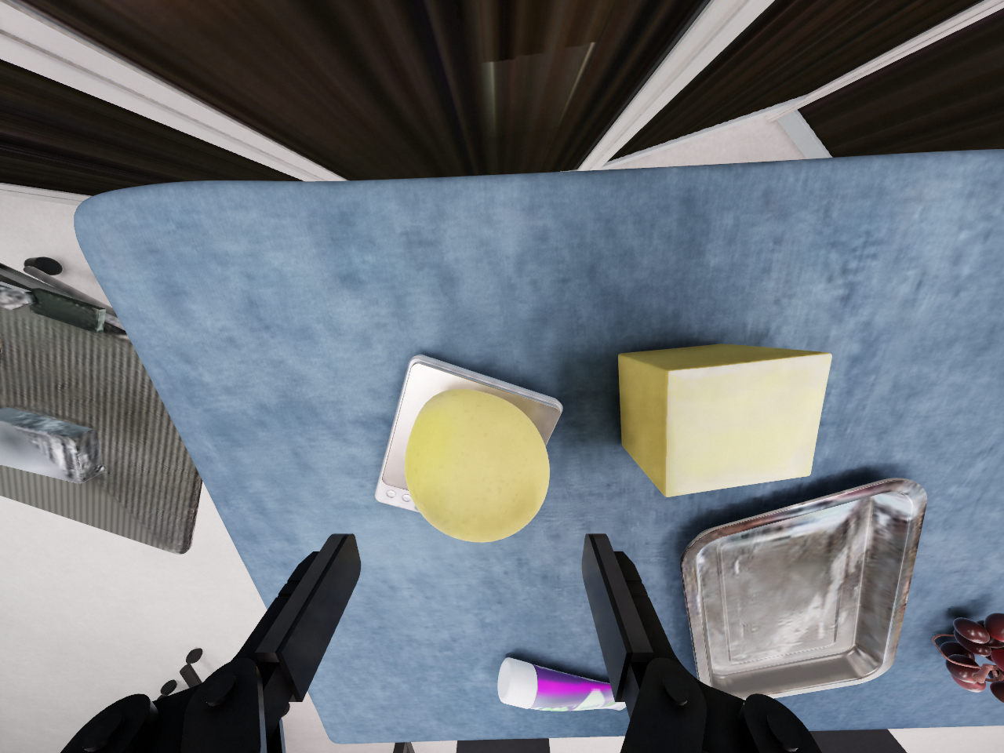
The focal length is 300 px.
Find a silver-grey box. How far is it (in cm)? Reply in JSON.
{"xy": [23, 434], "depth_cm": 49.4}
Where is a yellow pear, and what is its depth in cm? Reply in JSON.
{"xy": [471, 488], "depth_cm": 12.6}
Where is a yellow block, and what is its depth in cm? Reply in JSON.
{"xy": [689, 416], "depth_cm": 14.0}
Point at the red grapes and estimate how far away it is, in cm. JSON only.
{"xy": [983, 644], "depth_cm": 27.7}
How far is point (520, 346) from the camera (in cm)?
19.5
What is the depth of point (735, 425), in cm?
14.1
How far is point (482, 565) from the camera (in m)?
0.27
